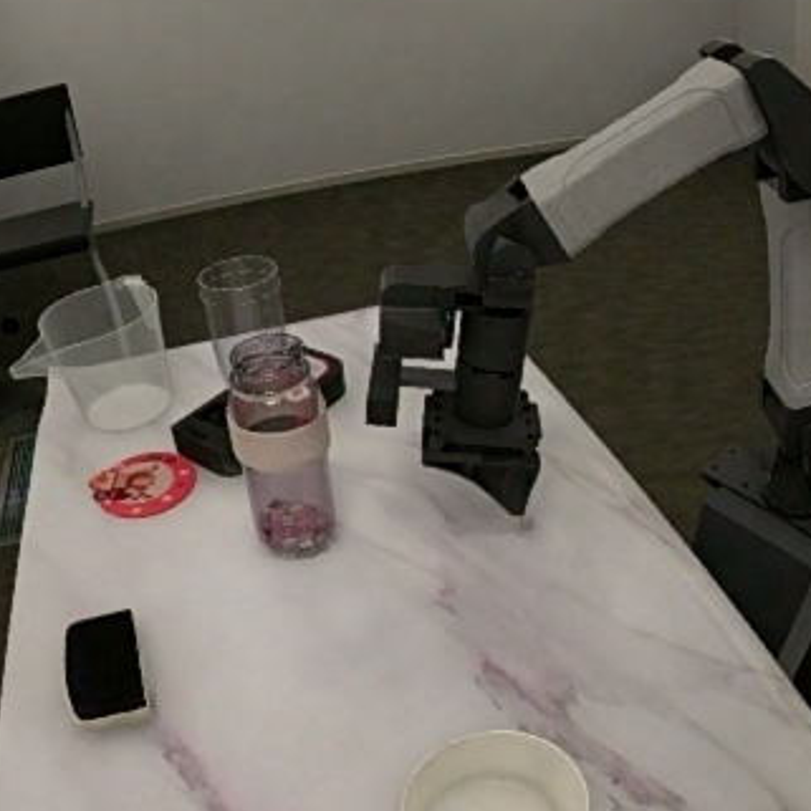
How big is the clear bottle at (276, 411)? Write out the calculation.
Real size ≈ 20.6 cm
Edge pixels: (263, 333), (300, 553)
Size in pixels = √((300 - 263)² + (553 - 333)²) = 223 px
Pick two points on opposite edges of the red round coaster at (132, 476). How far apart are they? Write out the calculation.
Real size ≈ 11.5 cm
Edge pixels: (98, 504), (194, 465)
Size in pixels = √((194 - 98)² + (504 - 465)²) = 104 px
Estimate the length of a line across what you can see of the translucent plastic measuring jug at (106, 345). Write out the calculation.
Real size ≈ 18.5 cm
Edge pixels: (48, 309), (171, 385)
Size in pixels = √((171 - 48)² + (385 - 309)²) = 145 px
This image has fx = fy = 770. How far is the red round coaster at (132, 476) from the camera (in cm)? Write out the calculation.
Depth = focal length × real size / size in pixels = 770 × 11.5 / 104 = 85.1 cm
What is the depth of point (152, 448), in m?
0.90
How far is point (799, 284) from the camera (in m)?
0.53
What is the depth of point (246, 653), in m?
0.62
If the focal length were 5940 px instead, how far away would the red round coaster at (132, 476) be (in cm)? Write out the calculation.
Depth = focal length × real size / size in pixels = 5940 × 11.5 / 104 = 656.8 cm
